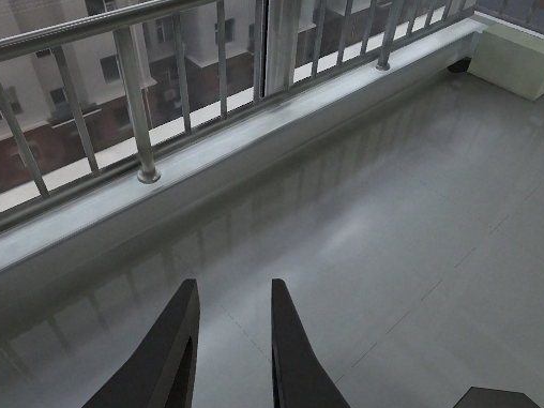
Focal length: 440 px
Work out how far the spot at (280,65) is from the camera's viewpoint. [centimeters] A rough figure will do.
About 140 cm
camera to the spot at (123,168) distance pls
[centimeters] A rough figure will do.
About 118 cm
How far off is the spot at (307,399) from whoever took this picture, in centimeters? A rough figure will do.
About 8 cm
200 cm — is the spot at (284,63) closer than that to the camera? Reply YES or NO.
YES
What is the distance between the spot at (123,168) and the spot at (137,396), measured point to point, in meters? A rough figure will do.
About 1.17 m
